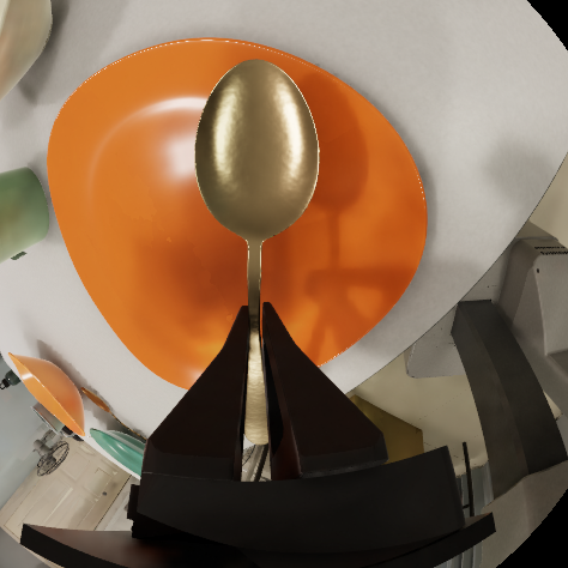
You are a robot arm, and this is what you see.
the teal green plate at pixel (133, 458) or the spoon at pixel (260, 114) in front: the spoon
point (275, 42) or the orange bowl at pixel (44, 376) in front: point (275, 42)
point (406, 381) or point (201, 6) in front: point (201, 6)
